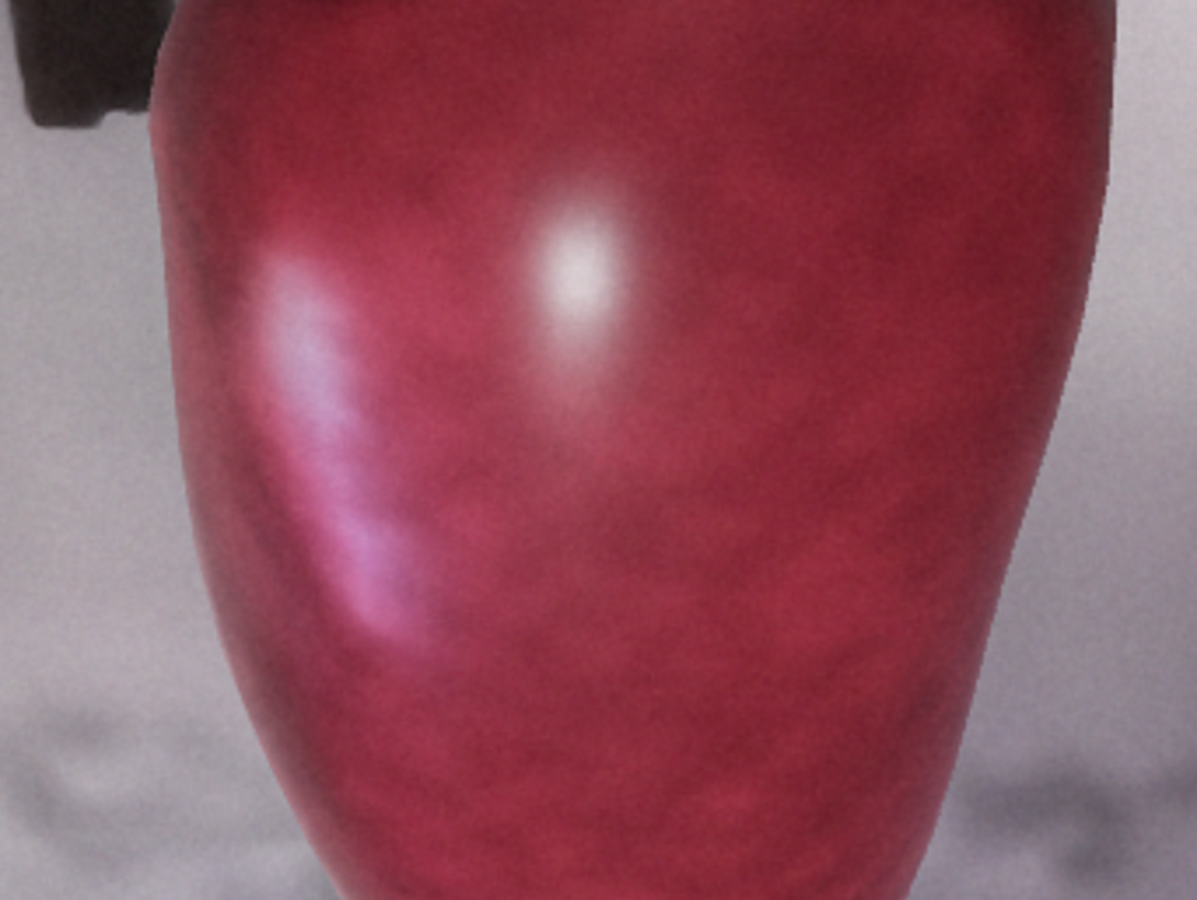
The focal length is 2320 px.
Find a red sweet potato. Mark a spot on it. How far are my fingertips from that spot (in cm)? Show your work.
Where the fingertips would meet: at (633, 422), depth ≈ 10.9 cm
Red sweet potato: at (554, 698), depth ≈ 10.2 cm
Forward = object depth - fingertip depth = 10.2 - 10.9 = -0.7 cm
Right of the fingertips ≈ -0.3 cm
Down from the fingertips ≈ 1.3 cm
Total distance = √(forward² + right² + down²) = √((-0.7)² + (-0.3)² + 1.3²) = 1.5 cm
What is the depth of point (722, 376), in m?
0.092
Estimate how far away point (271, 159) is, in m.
0.093
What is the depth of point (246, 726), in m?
0.157
